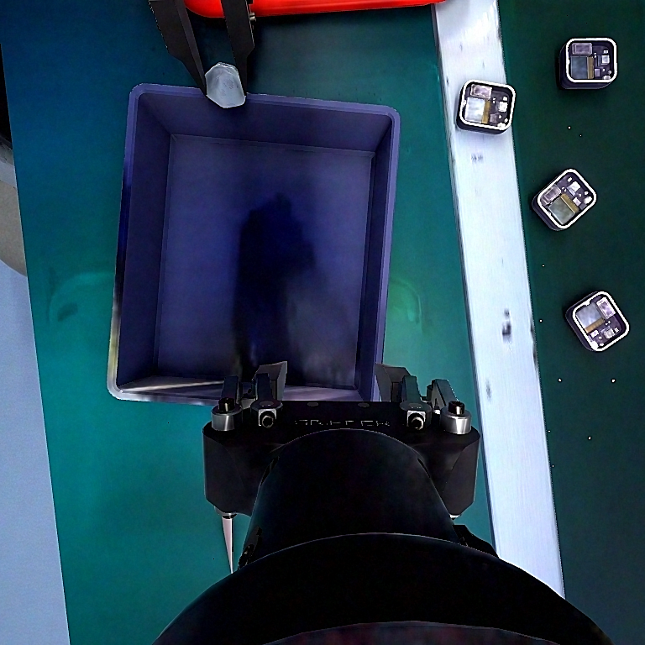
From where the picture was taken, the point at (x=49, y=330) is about 12.1 inches away.
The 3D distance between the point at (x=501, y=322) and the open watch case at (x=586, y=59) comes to 9.3 inches.
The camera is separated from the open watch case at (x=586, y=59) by 11.9 inches.
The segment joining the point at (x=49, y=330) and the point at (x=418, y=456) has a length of 13.3 inches.
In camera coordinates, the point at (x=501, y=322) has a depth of 12.1 inches.
